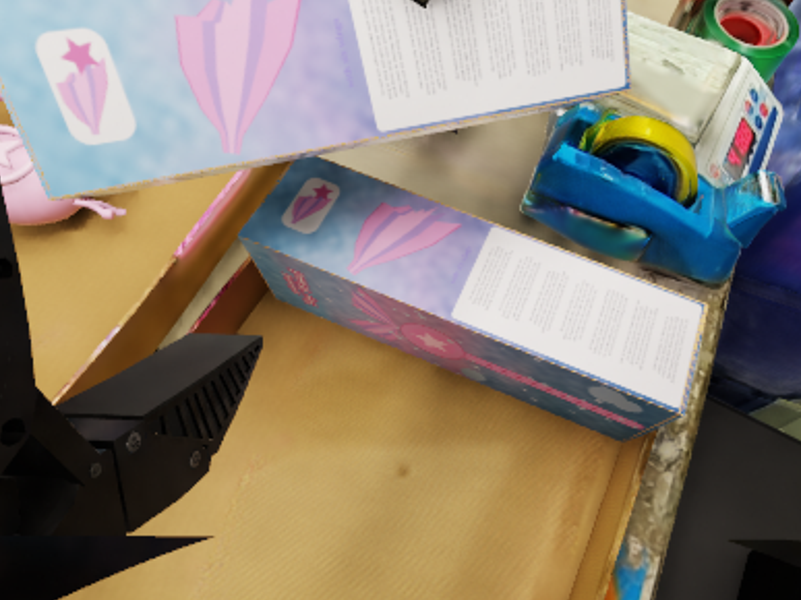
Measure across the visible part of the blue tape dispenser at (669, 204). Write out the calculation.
Real size: about 19.0 cm
Opposite edges: (544, 148), (751, 241)
Size in the image = sqrt((751 - 544)^2 + (241 - 148)^2) = 227 px
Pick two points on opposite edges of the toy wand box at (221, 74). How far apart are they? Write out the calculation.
Real size: about 31.8 cm
Opposite edges: (2, 96), (628, 35)
Size in the image = sqrt((628 - 2)^2 + (96 - 35)^2) = 629 px
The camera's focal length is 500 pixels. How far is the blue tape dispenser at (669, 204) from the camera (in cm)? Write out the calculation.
Depth = focal length * real size / size in the image = 500 * 19.0 / 227 = 41.9 cm
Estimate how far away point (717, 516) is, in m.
0.795
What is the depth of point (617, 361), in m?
0.324
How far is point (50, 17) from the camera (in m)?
0.214
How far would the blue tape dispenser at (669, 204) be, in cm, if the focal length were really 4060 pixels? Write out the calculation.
Depth = focal length * real size / size in the image = 4060 * 19.0 / 227 = 339.8 cm
